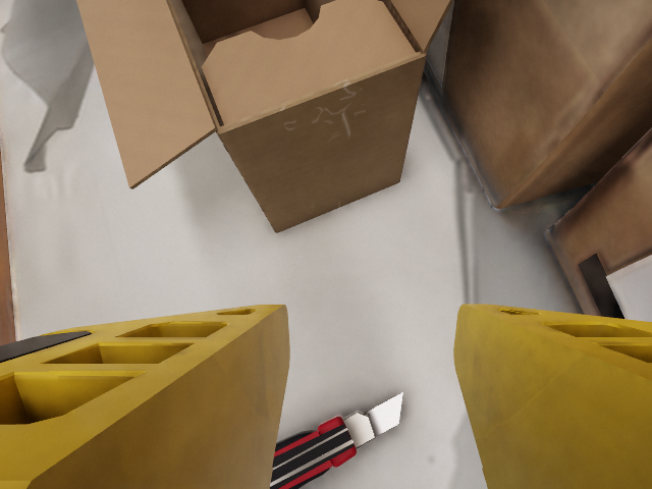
From the camera's point of view, how much farther is the spot at (x=459, y=431) than the spot at (x=337, y=4)? Answer in inches. Roughly is fine. Answer: 2 inches
How far are the spot at (x=109, y=264) and the spot at (x=337, y=4) from each other? Answer in inches. Roughly is fine. Answer: 10 inches
Let me know the depth of the spot at (x=571, y=187). Answer in inches. Roughly is fine. Answer: 12 inches
